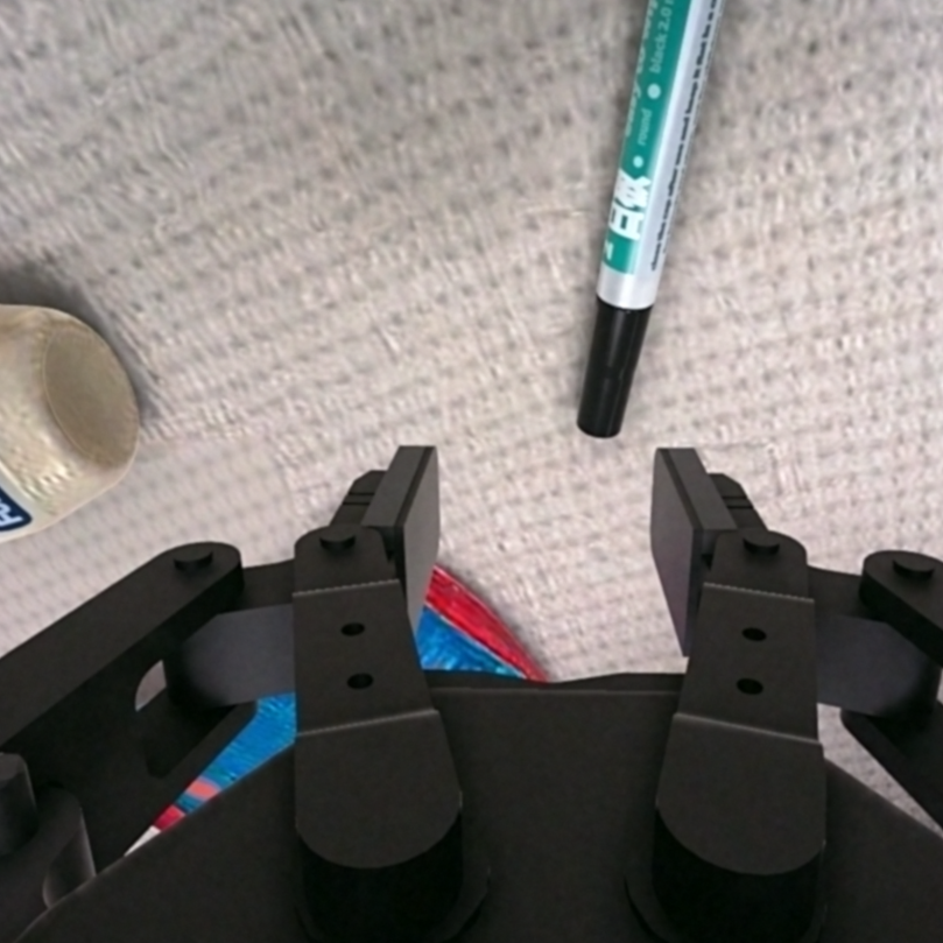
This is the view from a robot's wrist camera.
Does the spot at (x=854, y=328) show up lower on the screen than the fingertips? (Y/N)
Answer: N.
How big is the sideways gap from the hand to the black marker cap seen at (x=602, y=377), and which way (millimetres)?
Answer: Right 17 mm.
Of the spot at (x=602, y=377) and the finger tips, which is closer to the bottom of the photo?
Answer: The finger tips.
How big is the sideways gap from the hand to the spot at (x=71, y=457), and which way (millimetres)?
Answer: Left 127 mm.
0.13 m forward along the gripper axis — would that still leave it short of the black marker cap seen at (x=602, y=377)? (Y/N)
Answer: N.
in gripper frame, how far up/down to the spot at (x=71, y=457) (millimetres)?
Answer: Down 18 mm.
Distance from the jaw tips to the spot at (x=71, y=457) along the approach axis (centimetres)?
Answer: Around 6.5 cm.
